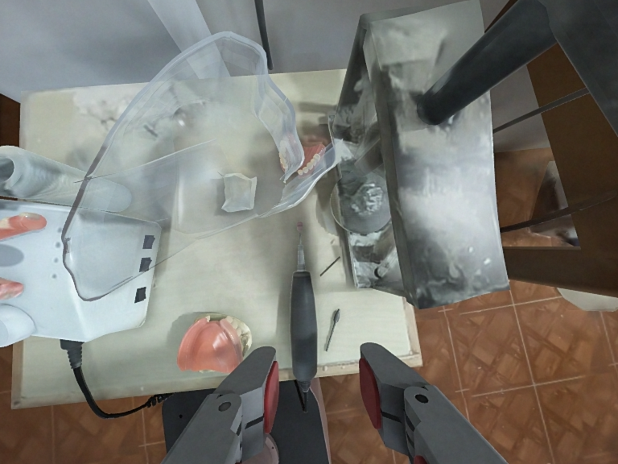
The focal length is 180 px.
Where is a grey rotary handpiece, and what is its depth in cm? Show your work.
Pixel: (304, 316)
Opposite edges: (303, 254), (303, 391)
Span in pixels = 391 - 254 = 137 px
True span ~ 14.1 cm
Distance from the camera = focal length * true span / span in pixels = 180 * 14.1 / 137 = 18.5 cm
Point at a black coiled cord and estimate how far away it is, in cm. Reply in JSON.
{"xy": [90, 399], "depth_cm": 19.6}
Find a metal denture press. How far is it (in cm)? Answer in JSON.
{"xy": [402, 229], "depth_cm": 9.9}
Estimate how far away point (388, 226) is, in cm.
20.7
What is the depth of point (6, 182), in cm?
13.8
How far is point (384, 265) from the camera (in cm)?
20.5
